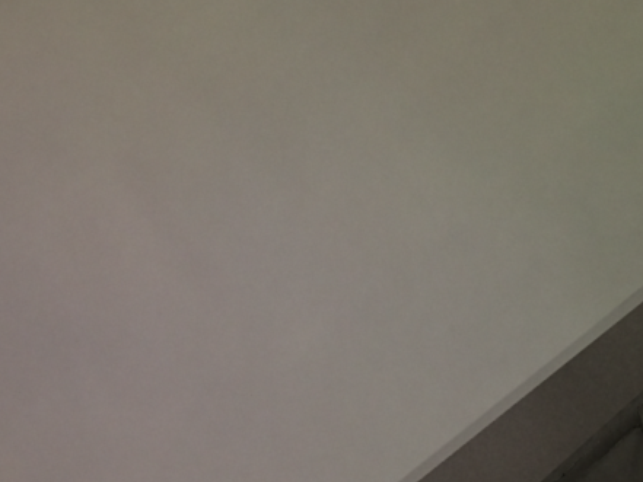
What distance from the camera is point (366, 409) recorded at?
1.641ft

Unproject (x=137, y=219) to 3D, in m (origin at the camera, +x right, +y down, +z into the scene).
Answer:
(-0.065, -0.008, 0.530)

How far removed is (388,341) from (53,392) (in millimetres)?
114

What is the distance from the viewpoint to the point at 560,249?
1.703 feet

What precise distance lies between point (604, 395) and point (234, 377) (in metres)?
0.805

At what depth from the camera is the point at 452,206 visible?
527 millimetres

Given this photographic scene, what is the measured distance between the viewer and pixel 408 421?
1.634ft

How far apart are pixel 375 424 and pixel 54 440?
0.106m

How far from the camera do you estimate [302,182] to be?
533 mm

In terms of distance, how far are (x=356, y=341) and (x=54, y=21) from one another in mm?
170

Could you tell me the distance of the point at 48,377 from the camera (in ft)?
1.670

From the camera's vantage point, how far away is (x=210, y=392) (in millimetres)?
505

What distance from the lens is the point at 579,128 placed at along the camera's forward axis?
0.537 meters

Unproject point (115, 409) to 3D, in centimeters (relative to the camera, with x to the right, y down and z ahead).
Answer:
(-6.8, 5.6, 50.4)

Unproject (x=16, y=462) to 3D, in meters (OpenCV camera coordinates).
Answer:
(-0.100, 0.073, 0.498)

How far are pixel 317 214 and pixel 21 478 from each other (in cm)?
13.4

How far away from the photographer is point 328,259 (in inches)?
20.52

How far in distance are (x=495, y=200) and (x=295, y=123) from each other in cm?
7.8
